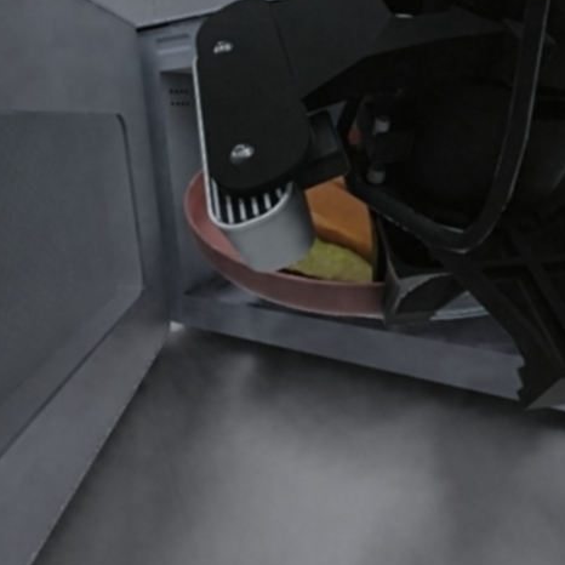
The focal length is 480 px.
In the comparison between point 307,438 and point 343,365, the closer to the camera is point 307,438.
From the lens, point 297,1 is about 13.4 cm away.
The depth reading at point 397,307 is 21.7 cm.
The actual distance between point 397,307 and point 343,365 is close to 16.8 cm.
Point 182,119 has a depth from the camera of 37.9 cm.
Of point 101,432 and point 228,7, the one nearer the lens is point 228,7.
